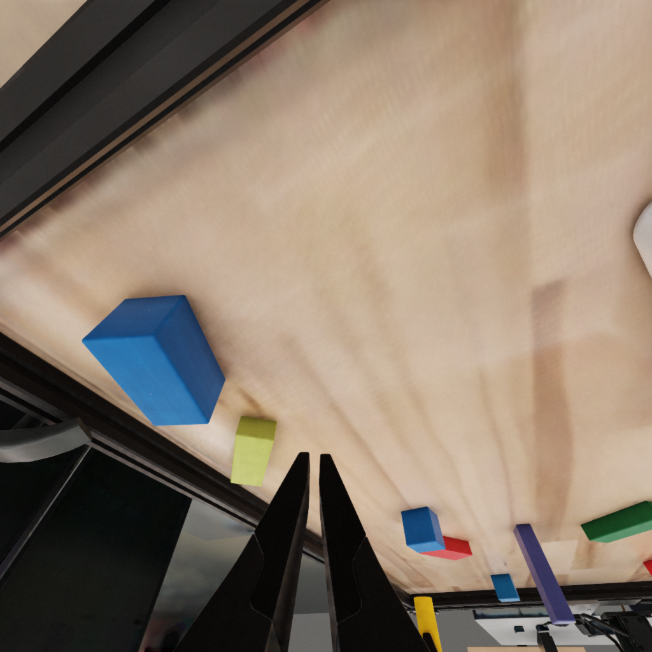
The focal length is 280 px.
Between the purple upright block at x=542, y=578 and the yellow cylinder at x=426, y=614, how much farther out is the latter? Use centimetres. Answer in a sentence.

The yellow cylinder at x=426, y=614 sits 15.6 cm further back.

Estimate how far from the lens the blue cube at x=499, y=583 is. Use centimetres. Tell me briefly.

Maybe 46.3 cm.

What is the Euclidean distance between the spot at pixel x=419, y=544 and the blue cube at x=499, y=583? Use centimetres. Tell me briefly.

About 35.3 cm apart.

